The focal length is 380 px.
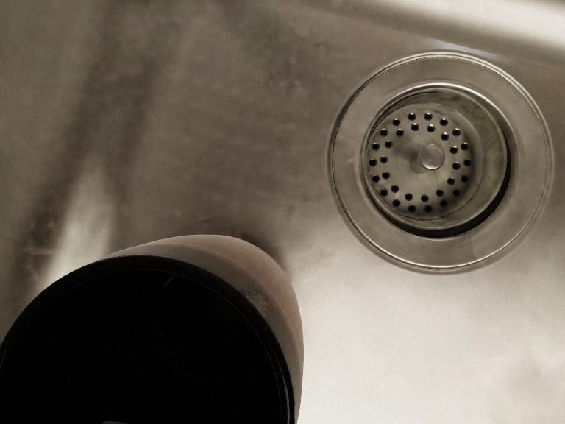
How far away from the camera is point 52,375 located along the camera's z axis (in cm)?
13.1

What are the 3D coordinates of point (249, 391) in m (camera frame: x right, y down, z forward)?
(-0.017, 0.092, 0.195)

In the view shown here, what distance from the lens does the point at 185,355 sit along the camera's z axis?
0.205 metres

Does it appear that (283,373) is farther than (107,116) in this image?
No

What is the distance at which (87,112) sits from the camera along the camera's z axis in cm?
20.1

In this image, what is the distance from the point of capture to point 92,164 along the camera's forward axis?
207 millimetres

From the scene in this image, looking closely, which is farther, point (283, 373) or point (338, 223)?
point (338, 223)

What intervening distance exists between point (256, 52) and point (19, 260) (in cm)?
16.5

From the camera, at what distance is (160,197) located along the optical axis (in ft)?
0.701

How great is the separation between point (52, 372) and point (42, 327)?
0.027 metres

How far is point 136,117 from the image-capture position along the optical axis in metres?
0.213

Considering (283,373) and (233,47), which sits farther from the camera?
(233,47)

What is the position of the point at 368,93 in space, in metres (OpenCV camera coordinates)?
(0.047, -0.065, 0.209)

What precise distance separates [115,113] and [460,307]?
0.705 feet

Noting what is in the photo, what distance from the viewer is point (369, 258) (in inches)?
8.14

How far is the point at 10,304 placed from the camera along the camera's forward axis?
7.57 inches
